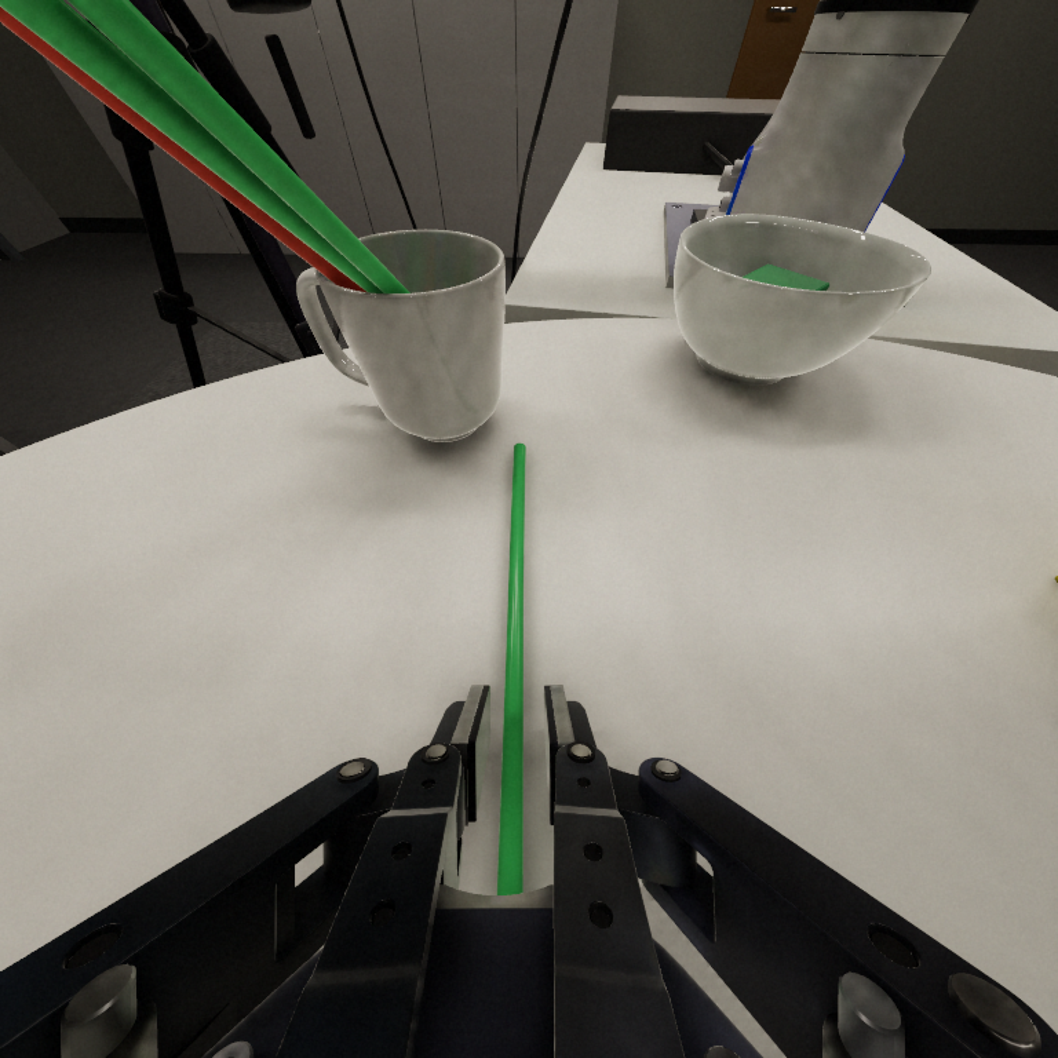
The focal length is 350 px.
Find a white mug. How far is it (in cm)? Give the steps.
Location: (456, 379)
Edge pixels: (400, 230), (400, 428)
Size in the image = 428 - 230 = 198 px
True size ~ 11.1 cm
Depth = focal length * true size / size in the image = 350 * 11.1 / 198 = 19.6 cm
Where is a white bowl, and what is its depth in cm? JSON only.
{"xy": [790, 324], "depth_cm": 21.3}
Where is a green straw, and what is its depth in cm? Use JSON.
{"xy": [510, 835], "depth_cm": 11.5}
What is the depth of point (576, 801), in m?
0.07
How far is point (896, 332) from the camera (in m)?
0.34
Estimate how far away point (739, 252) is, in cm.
29.9
